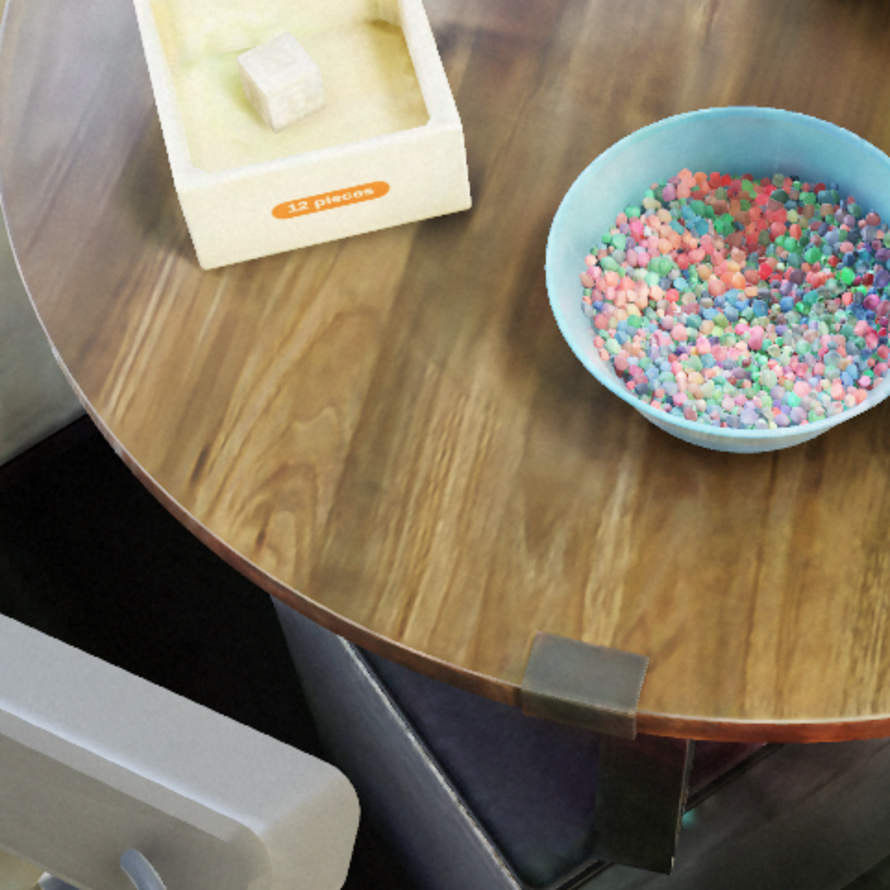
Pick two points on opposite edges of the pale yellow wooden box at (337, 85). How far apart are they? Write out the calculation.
Real span: about 13.1 cm
Edges: (161, 127), (440, 62)
Span in pixels = sqrt((440 - 161)^2 + (127 - 62)^2) = 286 px
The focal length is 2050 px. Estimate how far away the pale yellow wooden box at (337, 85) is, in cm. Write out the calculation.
Distance from the camera = focal length * real span / span in pixels = 2050 * 13.1 / 286 = 93.9 cm
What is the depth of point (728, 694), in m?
0.855
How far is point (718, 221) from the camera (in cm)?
93.6
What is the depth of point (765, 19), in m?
1.052
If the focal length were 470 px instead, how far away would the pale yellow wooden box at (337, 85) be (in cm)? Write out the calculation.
Distance from the camera = focal length * real span / span in pixels = 470 * 13.1 / 286 = 21.5 cm
